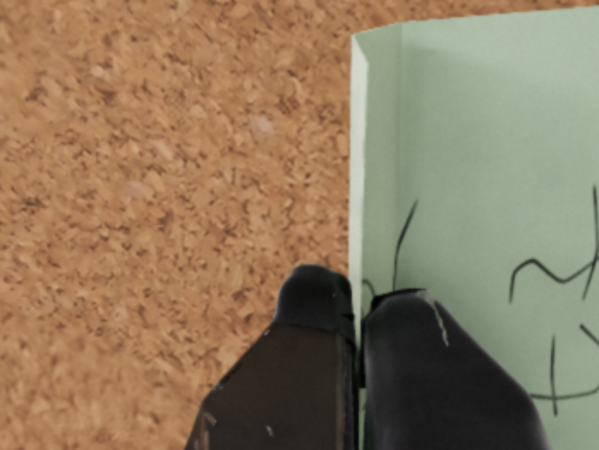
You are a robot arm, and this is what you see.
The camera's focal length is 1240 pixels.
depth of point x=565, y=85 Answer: About 10.2 cm.
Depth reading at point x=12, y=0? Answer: It's about 18.9 cm away.
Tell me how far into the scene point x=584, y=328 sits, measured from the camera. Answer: Somewhere near 11.1 cm.
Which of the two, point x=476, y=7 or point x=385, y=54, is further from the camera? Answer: That would be point x=476, y=7.
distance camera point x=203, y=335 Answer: Depth: 19.1 cm.
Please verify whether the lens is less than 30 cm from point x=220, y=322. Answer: Yes.
